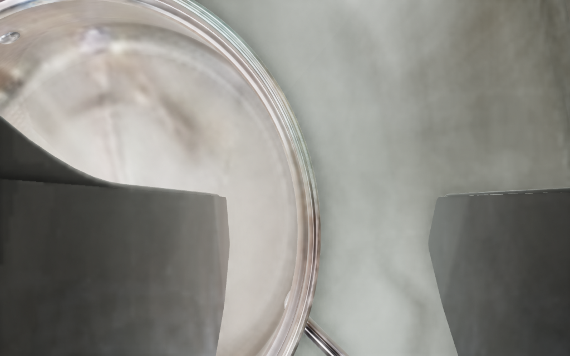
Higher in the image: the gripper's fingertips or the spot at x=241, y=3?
the spot at x=241, y=3
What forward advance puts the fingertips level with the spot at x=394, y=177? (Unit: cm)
3cm
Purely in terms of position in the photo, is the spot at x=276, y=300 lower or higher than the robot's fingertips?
lower
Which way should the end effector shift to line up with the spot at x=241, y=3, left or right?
left
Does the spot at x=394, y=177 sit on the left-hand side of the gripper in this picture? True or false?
false
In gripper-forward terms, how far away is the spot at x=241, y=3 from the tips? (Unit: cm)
6cm
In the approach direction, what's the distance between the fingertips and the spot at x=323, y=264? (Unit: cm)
2cm
